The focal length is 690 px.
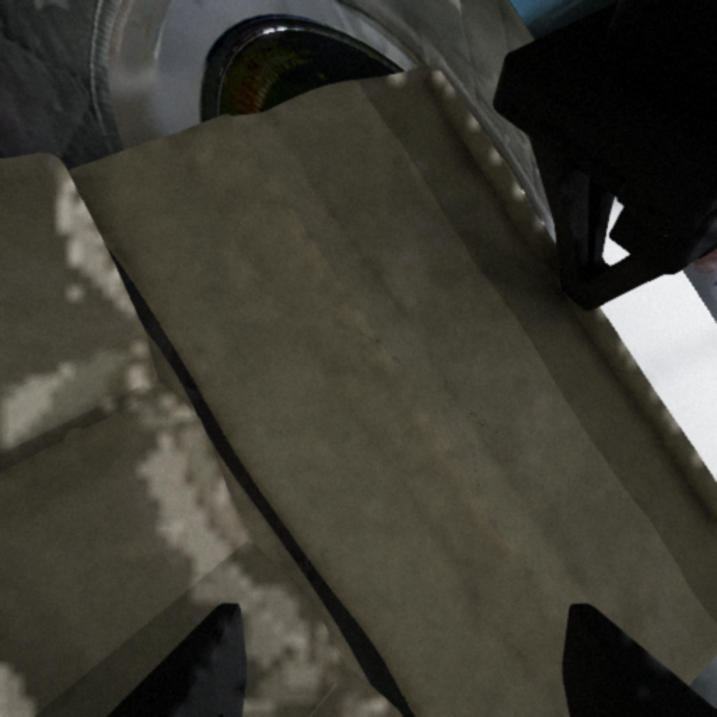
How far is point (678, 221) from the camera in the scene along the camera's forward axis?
0.161m

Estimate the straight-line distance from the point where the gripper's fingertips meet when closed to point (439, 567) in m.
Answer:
0.124

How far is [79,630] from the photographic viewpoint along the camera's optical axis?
158 millimetres

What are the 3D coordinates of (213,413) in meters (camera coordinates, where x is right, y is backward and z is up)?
(-0.044, -0.212, -0.017)

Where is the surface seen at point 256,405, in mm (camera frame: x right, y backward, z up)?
(-32, -217, -15)

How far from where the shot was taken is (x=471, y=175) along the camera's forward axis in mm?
270

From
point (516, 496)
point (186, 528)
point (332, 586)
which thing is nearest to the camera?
point (186, 528)

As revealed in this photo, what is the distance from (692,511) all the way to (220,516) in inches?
7.21

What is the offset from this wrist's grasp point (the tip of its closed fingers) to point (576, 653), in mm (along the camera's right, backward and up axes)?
(24, 7, 0)

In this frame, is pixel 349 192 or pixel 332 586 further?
pixel 349 192

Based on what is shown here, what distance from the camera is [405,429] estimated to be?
22.8 centimetres

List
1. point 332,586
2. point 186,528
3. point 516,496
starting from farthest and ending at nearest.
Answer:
point 516,496
point 332,586
point 186,528

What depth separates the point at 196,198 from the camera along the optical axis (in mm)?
226

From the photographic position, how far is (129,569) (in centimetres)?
17.1

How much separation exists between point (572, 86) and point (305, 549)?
0.489ft

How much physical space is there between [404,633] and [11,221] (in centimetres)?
16.2

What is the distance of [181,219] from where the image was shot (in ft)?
0.727

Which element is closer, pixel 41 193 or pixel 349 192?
pixel 41 193

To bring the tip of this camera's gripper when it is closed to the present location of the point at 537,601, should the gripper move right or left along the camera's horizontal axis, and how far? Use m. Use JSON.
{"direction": "right", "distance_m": 0.051}

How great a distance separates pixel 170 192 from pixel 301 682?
0.153 metres

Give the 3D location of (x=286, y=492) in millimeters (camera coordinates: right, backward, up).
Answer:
(-22, -213, -41)

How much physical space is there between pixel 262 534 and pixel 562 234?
5.74 inches

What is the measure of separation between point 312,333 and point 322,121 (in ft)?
0.263

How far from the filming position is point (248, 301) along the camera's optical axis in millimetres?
224

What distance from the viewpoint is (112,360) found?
0.188 meters

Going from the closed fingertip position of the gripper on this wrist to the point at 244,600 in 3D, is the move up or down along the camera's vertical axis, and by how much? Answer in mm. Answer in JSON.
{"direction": "down", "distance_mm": 24}

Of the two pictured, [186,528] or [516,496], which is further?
[516,496]
